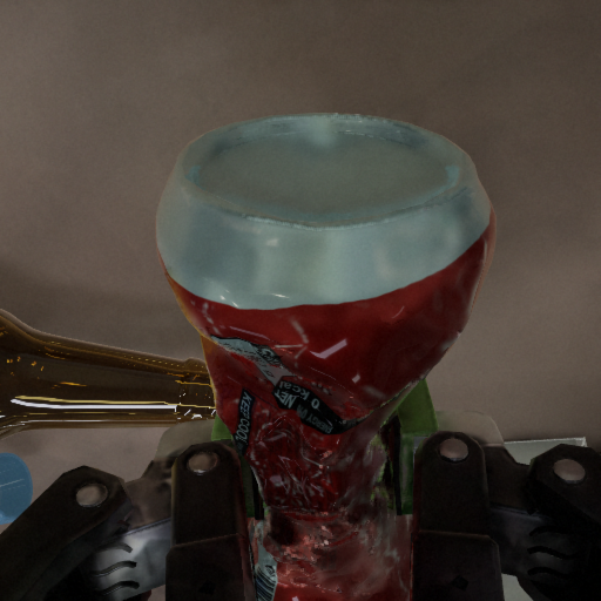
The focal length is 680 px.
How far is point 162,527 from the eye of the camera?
116mm

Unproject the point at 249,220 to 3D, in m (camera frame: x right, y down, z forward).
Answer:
(-0.006, -0.010, 0.086)

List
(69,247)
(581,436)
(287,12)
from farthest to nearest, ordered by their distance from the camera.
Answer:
(581,436)
(69,247)
(287,12)

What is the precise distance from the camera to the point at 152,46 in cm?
19.7

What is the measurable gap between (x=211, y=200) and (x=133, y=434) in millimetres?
244

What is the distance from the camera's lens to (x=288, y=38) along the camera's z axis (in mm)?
196

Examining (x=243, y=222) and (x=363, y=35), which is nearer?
(x=243, y=222)

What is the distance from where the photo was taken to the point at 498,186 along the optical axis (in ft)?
0.748

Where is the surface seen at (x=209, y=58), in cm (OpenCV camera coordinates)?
(-2.6, -7.1, 19.9)

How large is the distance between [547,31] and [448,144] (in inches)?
4.44

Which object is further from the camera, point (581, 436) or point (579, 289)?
point (581, 436)

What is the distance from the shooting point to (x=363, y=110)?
0.690 feet

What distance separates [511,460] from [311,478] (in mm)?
39

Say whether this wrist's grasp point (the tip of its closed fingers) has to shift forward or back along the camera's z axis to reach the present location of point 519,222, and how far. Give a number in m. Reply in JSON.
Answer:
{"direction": "forward", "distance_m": 0.074}

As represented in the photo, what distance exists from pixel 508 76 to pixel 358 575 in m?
0.148

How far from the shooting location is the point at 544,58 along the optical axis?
0.200 metres

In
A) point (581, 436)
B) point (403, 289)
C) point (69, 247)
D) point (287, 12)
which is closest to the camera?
point (403, 289)

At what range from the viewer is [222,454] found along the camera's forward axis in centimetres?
12.1

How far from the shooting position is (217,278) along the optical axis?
8.6cm

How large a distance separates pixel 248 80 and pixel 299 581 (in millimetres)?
140

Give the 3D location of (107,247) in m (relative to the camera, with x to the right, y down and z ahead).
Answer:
(-0.069, -0.019, 0.244)

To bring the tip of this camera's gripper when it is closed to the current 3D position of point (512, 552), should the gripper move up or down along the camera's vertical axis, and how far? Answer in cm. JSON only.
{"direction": "down", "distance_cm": 2.7}

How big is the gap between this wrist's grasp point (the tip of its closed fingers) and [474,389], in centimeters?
14.9

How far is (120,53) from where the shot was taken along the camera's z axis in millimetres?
198

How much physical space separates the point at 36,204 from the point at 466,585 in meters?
0.193

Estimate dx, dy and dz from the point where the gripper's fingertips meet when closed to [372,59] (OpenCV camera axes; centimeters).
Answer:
(1.6, -8.7, 3.6)

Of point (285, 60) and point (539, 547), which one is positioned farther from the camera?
point (285, 60)
